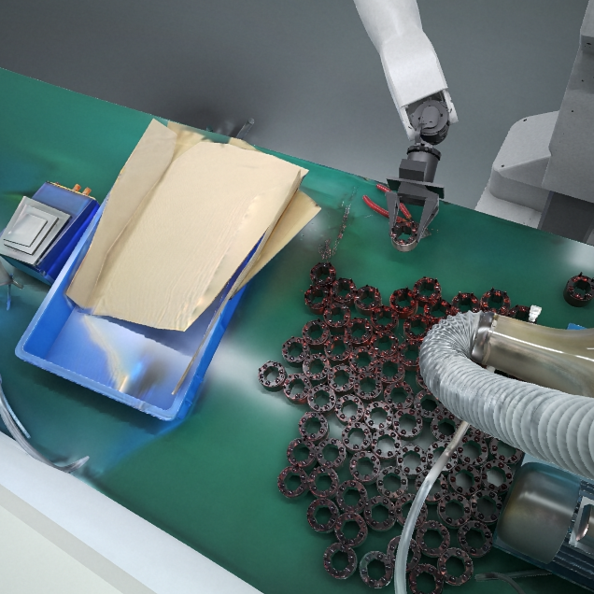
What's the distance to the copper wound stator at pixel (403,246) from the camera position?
Maybe 1.037m.

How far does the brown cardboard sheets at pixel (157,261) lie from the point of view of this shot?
Estimated at 1.137m.

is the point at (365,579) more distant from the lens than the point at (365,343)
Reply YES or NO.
NO

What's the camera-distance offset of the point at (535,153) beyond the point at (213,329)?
Just about 0.536m.

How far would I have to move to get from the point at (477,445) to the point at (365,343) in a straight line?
0.248m

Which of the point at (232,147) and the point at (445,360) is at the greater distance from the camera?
The point at (232,147) is farther.

